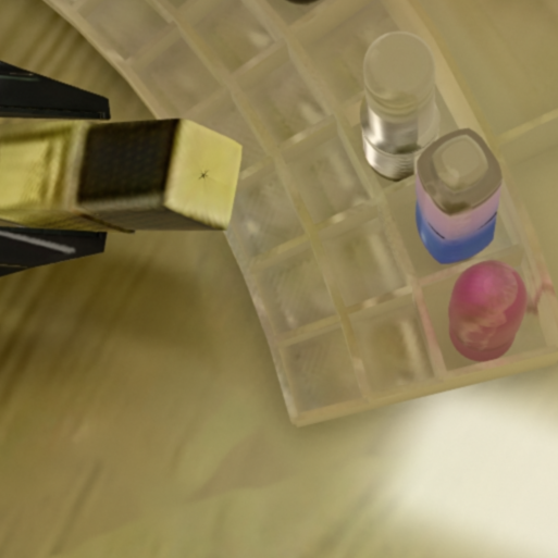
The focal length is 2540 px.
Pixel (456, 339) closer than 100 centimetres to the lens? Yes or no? Yes
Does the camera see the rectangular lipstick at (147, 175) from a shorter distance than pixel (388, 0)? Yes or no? Yes
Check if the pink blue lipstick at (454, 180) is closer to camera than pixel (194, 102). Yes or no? Yes
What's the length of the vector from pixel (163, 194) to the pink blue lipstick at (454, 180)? 9.1 centimetres
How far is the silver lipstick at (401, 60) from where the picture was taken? 60.7 centimetres
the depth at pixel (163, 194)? 54.4 centimetres
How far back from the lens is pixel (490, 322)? 62.4 centimetres
